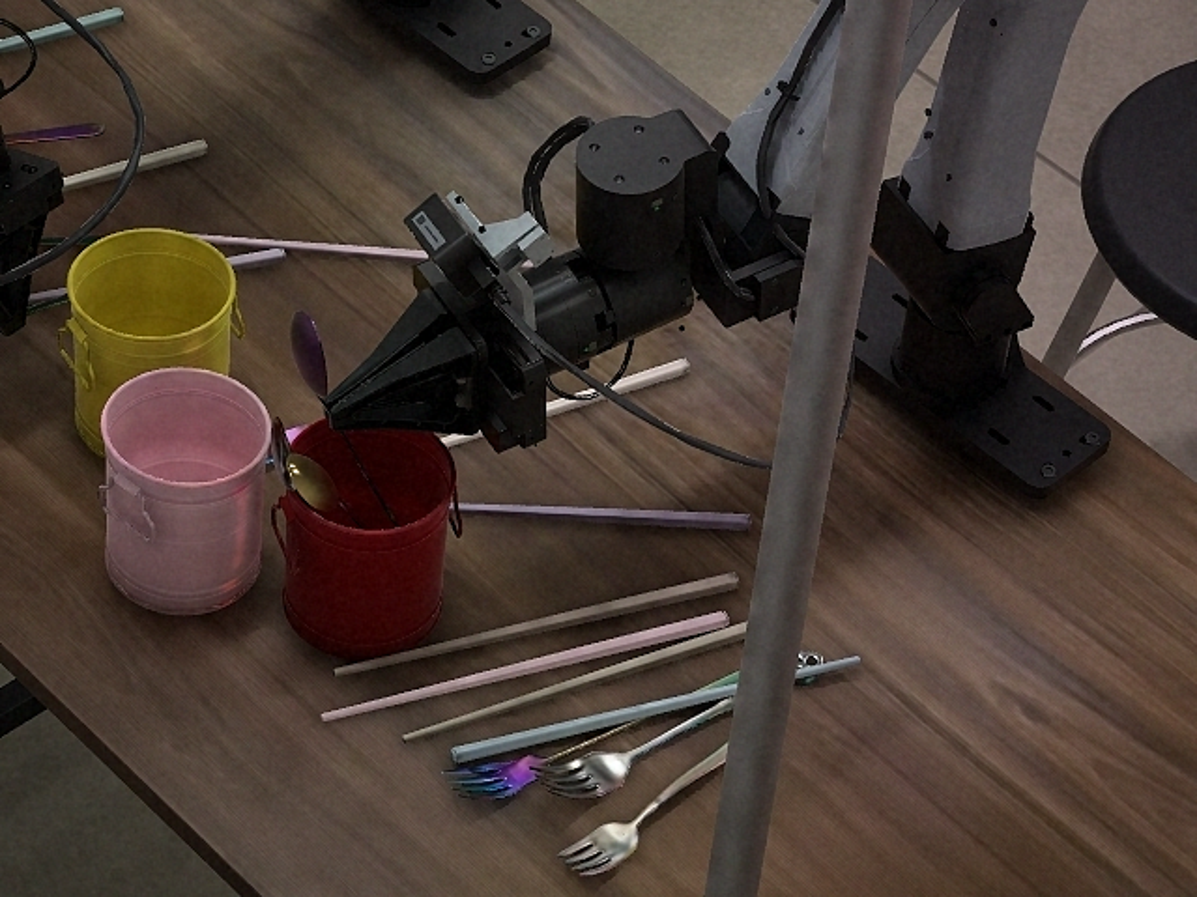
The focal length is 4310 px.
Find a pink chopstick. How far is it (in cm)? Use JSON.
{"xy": [694, 623], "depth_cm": 238.5}
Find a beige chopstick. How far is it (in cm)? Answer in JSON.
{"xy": [590, 613], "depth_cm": 238.5}
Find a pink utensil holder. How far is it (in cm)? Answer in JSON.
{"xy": [176, 546], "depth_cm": 232.7}
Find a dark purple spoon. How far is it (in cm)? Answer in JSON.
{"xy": [317, 380], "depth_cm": 219.0}
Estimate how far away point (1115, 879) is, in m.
2.295
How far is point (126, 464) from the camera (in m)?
2.293
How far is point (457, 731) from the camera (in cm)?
232.9
